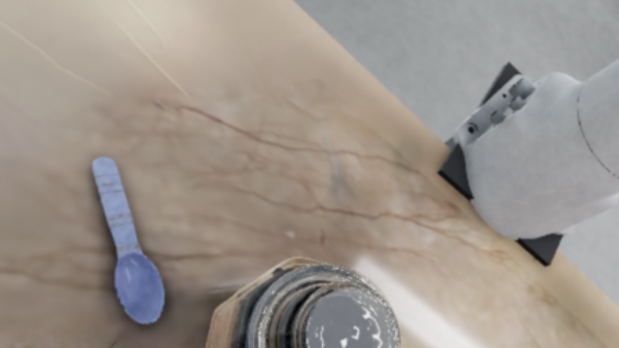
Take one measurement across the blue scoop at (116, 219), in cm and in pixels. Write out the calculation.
Real size: about 14.5 cm
Endpoints: (96, 158), (151, 323)
Apparent size = sqrt((151 - 96)^2 + (323 - 158)^2) = 174 px
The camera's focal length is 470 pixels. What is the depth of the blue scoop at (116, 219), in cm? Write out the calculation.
Depth = focal length * real size / apparent size = 470 * 14.5 / 174 = 39.2 cm
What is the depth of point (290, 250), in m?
0.440
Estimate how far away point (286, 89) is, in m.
0.481
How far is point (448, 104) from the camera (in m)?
1.569
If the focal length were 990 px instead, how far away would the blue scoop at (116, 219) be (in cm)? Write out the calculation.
Depth = focal length * real size / apparent size = 990 * 14.5 / 174 = 82.5 cm
